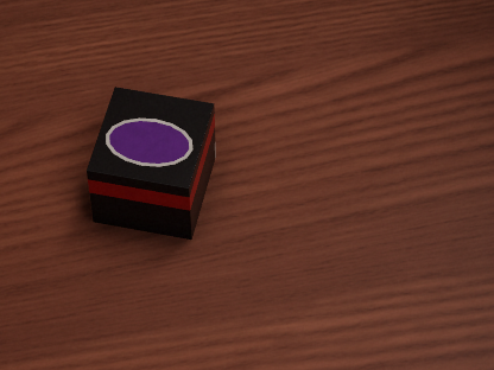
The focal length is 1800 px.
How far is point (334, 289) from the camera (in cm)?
71.8
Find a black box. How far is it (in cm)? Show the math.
Location: (130, 168)
Edges: (139, 230), (163, 95)
Apparent size = sqrt((163 - 139)**2 + (230 - 95)**2) = 137 px
Actual size ~ 5.6 cm
Distance from the camera = focal length * actual size / apparent size = 1800 * 5.6 / 137 = 73.6 cm
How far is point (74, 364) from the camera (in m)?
0.701
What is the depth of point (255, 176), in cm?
75.4
